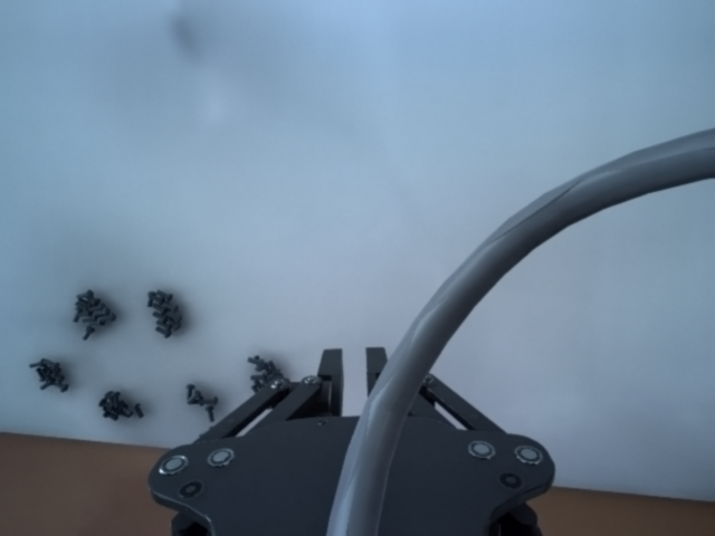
<question>What's the depth to the spot at (35, 419) (meters)? Return JSON.</question>
<answer>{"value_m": 0.278}</answer>
<question>What's the straight distance from the spot at (427, 334) over to the spot at (398, 302) (meters)? Return JSON.</question>
<answer>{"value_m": 0.207}</answer>
<question>How far is the spot at (427, 334) from where the picture was taken (meters)? Return JSON.</question>
<answer>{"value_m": 0.030}</answer>
<question>what depth is the spot at (532, 143) at
[meters] Return JSON.</question>
<answer>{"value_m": 0.217}</answer>
<question>how far away is the spot at (712, 123) from the camera in this shot
[meters] Return JSON.</question>
<answer>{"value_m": 0.205}</answer>
<question>From this vantage point, how far off is the spot at (218, 249) (meters)? Return JSON.</question>
<answer>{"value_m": 0.248}</answer>
<question>In this picture, how far from the camera is the spot at (68, 333) (meters)? Return JSON.</question>
<answer>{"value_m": 0.268}</answer>
